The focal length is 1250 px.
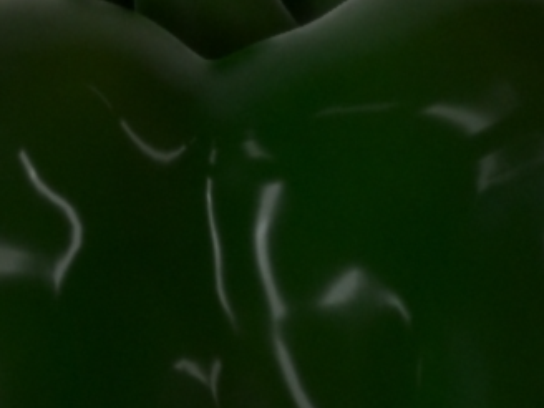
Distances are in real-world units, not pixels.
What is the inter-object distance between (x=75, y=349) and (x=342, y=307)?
0.061ft

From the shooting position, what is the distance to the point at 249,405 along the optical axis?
8.9 centimetres

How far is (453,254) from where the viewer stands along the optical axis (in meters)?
0.085

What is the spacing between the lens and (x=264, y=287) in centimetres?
8.6

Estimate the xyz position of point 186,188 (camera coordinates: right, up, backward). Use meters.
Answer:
(-0.006, 0.001, -0.085)

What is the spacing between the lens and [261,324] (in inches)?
3.41

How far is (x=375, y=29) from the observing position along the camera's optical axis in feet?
0.292

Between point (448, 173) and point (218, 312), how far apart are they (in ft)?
0.061

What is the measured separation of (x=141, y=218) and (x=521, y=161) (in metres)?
0.026

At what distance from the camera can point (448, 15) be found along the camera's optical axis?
8.9 cm

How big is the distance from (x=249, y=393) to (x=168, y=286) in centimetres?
1.0

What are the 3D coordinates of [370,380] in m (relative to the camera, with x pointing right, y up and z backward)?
(0.007, -0.012, -0.087)

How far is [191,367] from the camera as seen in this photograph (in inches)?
3.46

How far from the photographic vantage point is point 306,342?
0.086 metres

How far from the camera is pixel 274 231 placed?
84 mm

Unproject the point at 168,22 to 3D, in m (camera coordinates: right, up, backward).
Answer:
(-0.009, 0.015, -0.107)

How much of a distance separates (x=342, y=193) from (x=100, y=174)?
16 millimetres
